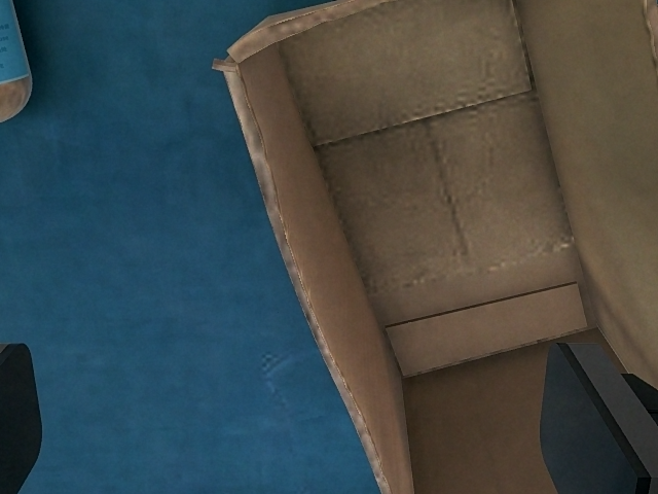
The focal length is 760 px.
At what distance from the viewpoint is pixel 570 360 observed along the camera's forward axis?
0.115 metres

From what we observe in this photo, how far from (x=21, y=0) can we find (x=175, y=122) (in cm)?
9.6

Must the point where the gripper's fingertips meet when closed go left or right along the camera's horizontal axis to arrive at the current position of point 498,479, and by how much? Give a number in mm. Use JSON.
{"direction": "right", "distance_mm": 87}

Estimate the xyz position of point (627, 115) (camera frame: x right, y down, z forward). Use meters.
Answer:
(0.112, -0.049, 0.284)

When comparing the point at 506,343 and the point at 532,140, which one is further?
the point at 506,343

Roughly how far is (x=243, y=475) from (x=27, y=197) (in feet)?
0.716

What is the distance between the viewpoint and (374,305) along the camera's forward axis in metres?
0.441

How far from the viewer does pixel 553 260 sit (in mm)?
432

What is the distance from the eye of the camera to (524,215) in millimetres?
422

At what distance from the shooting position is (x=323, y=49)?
1.266ft

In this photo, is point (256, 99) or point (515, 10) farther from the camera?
point (515, 10)

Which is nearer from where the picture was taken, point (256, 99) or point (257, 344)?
point (256, 99)

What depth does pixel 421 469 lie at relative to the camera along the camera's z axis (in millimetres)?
377

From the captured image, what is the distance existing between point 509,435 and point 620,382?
29.3cm

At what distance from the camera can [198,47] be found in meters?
0.393

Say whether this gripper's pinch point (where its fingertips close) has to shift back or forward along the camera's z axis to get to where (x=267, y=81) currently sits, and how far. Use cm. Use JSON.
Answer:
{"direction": "forward", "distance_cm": 17.7}

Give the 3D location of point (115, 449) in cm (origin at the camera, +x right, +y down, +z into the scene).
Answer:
(-13.5, 12.8, 47.9)

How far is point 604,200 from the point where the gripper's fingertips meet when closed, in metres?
0.257

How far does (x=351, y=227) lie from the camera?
0.424 metres

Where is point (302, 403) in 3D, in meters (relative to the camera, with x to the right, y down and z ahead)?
(-0.016, 0.097, 0.469)

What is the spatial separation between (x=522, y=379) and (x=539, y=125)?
0.465 feet

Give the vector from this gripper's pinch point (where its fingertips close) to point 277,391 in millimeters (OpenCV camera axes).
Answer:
(-25, 66, 333)

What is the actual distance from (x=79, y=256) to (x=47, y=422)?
0.115 m

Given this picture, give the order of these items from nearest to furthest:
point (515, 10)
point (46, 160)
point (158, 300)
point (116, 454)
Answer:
point (515, 10) → point (46, 160) → point (158, 300) → point (116, 454)

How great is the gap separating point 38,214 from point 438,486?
0.260 metres

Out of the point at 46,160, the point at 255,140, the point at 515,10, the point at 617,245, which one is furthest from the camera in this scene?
the point at 46,160

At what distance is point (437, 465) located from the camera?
1.241 ft
